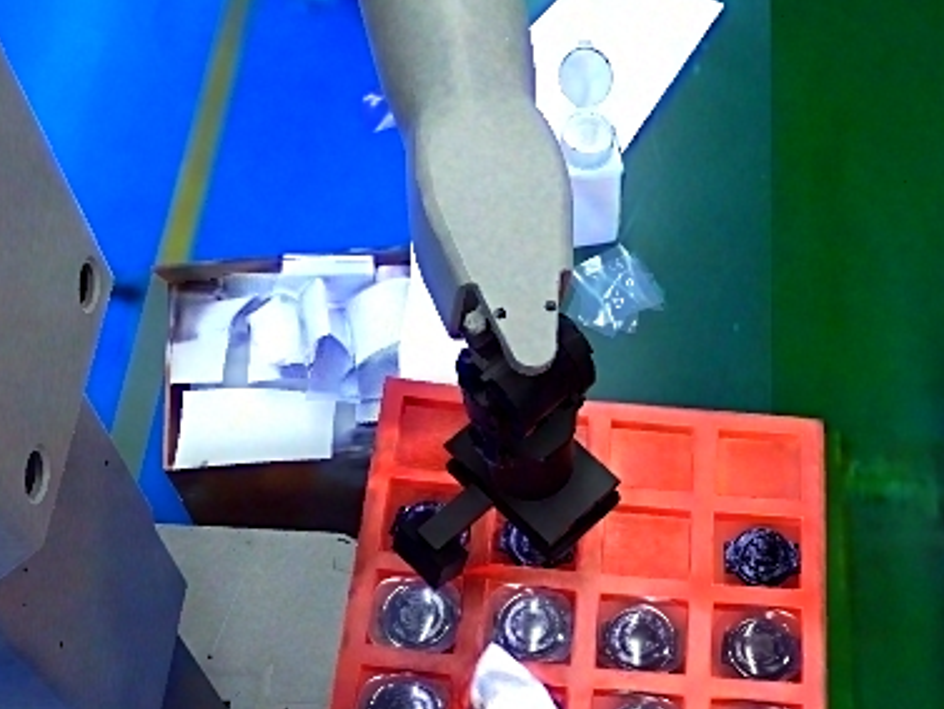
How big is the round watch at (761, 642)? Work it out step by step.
Physical size ≈ 6.6 cm
Opposite edges: (711, 642), (803, 642)
Size in pixels = 803 − 711 = 92 px
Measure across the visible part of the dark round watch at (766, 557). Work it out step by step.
Physical size ≈ 5.5 cm
Opposite edges: (724, 557), (798, 557)
Size in pixels = 798 − 724 = 74 px
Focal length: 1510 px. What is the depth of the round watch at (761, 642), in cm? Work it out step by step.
Distance = focal length × physical size ÷ size in pixels = 1510 × 6.6 ÷ 92 = 108.3 cm
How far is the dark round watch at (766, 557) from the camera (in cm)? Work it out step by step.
Distance = focal length × physical size ÷ size in pixels = 1510 × 5.5 ÷ 74 = 112.2 cm
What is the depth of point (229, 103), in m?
2.225
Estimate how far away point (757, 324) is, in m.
1.234
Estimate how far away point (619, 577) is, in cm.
108.7
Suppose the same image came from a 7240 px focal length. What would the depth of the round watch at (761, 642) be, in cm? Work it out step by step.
Distance = focal length × physical size ÷ size in pixels = 7240 × 6.6 ÷ 92 = 519.4 cm
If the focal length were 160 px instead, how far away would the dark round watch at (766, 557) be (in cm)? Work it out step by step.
Distance = focal length × physical size ÷ size in pixels = 160 × 5.5 ÷ 74 = 11.9 cm
